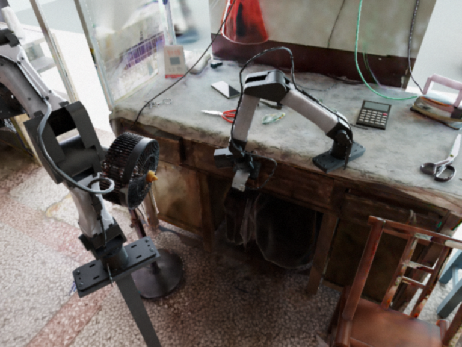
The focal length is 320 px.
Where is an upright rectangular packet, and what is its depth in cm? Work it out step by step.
Pixel: (178, 62)
Endpoints: (164, 62), (185, 60)
Span in the image = √((185 − 164)² + (62 − 60)²) = 21 px
True span ≈ 11.0 cm
Depth = focal length × true span ÷ span in the image = 320 × 11.0 ÷ 21 = 167.6 cm
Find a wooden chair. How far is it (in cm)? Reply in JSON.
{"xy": [365, 320], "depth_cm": 120.4}
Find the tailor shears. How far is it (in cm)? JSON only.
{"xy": [454, 150], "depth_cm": 114.6}
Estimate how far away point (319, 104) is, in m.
1.019
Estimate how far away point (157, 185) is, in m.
1.788
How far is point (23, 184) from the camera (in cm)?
243.9
